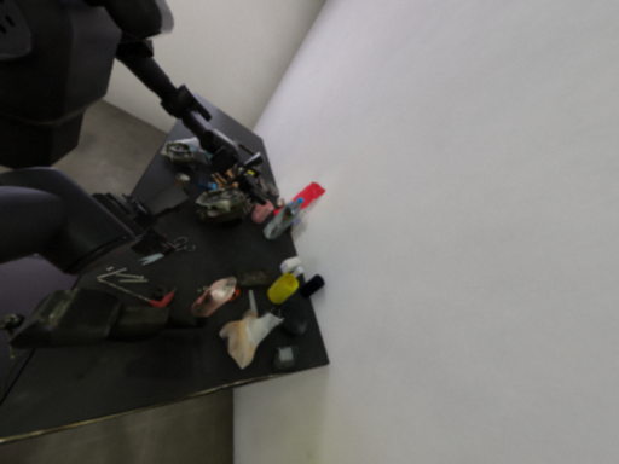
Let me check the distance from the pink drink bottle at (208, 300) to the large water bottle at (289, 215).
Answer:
About 55.4 cm
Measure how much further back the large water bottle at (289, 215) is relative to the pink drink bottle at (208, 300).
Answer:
About 45.5 cm
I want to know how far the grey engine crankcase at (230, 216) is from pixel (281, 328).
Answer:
About 50.7 cm
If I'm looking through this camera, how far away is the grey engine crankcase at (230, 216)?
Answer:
About 80.4 cm
